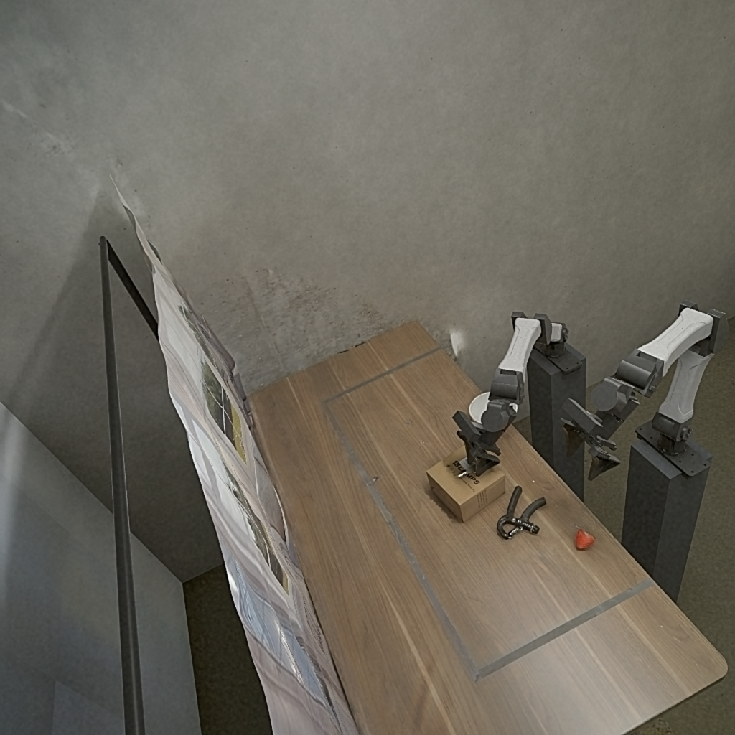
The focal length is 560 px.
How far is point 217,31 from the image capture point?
58.48 inches

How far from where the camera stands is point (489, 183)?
6.713ft

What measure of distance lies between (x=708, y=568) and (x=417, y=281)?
5.063 ft

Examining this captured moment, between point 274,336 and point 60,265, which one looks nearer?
point 60,265

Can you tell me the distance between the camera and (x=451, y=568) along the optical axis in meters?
1.433

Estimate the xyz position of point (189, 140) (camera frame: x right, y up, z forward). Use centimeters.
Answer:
(-50.9, 64.8, 160.7)

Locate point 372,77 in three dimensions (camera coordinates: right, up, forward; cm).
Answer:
(1.6, 87.2, 169.6)

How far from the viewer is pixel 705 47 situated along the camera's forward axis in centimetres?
206.1

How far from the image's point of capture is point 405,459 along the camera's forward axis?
1733 mm

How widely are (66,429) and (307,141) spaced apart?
4.209ft

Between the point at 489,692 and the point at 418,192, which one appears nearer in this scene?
the point at 489,692

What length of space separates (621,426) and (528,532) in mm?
1483

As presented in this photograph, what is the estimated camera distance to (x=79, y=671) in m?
1.574

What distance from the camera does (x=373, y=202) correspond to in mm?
1922

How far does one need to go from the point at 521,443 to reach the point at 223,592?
1.607m

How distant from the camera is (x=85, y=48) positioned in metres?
1.404

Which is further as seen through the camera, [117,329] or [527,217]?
[527,217]
